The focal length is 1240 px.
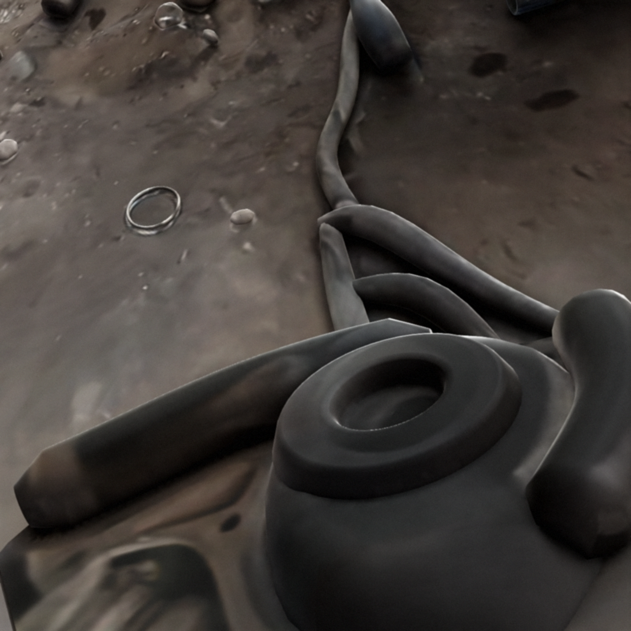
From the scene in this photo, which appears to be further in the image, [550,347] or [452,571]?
[550,347]

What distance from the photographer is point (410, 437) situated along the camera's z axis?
0.545m

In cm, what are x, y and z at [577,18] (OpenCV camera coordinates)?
(19.6, -22.2, 93.1)

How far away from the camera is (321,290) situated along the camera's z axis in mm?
797

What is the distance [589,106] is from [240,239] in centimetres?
26.0

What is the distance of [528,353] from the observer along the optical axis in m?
0.606

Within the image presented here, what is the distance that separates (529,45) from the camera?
0.919m

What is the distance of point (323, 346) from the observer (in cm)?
65.0

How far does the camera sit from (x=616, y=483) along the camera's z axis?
0.494 meters

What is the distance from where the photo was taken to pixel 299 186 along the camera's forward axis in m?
0.862

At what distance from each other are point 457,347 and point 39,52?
0.562m

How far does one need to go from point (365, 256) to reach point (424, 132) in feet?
0.395

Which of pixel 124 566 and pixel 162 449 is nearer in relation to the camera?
pixel 124 566

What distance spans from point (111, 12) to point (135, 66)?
0.310 ft

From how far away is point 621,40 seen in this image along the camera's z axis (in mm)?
907

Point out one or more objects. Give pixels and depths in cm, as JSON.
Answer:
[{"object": "wire ring", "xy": [138, 195], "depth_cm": 88.8}, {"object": "dark blue handle", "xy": [393, 58], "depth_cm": 90.4}]

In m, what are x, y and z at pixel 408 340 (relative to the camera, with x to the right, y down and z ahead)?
(0.047, 0.013, 0.620)

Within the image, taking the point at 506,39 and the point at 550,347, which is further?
the point at 506,39
